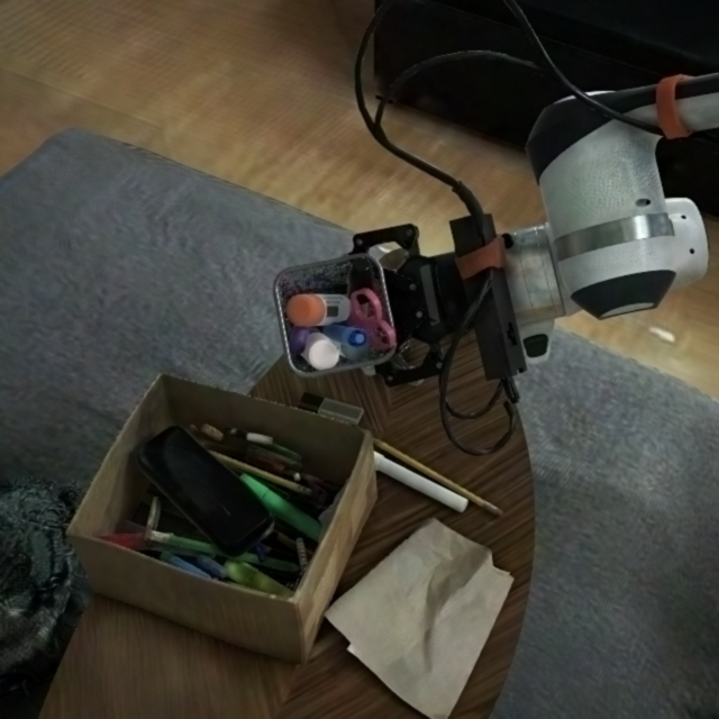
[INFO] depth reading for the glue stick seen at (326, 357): 103 cm
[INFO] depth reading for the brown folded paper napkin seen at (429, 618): 109 cm
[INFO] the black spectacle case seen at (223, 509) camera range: 109 cm
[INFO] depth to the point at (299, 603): 100 cm
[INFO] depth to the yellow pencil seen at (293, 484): 114 cm
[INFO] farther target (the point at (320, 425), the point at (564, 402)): the point at (564, 402)
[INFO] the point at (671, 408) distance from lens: 186 cm
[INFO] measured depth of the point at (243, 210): 215 cm
